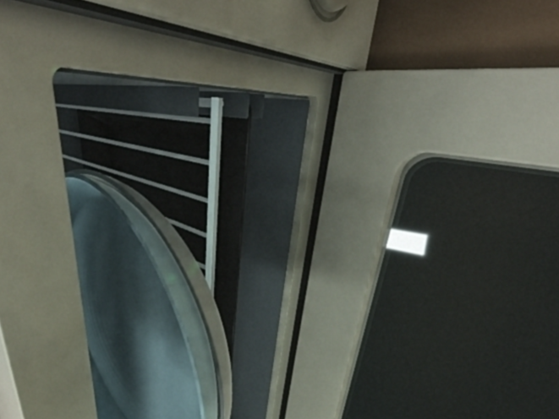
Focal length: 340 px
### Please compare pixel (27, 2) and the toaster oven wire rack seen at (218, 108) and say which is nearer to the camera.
Pixel (27, 2).

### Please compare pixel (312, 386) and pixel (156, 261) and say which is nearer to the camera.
Pixel (156, 261).

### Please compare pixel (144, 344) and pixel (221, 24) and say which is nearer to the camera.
Pixel (221, 24).

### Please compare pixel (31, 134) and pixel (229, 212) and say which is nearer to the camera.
Pixel (31, 134).

